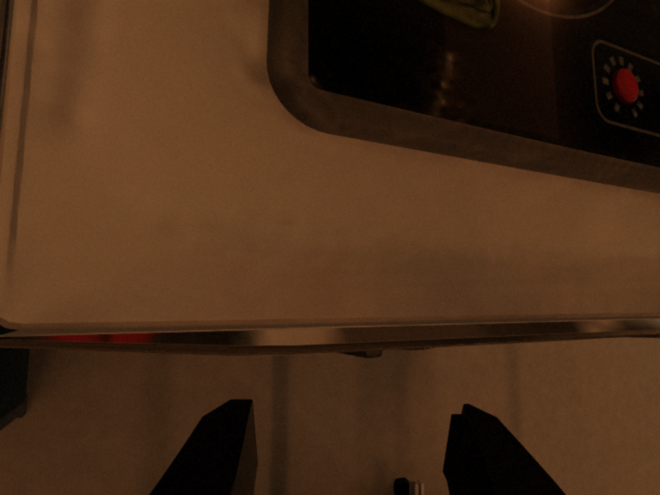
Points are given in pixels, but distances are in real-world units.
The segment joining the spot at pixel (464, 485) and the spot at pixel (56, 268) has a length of 10 centimeters.
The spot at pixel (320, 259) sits 10 centimeters from the camera.
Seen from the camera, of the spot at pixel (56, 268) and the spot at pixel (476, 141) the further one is the spot at pixel (476, 141).
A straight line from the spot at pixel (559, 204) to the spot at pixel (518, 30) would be 5 centimeters long.
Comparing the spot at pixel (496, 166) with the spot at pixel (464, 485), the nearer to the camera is the spot at pixel (464, 485).
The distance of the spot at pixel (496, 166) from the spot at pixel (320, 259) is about 6 centimeters.
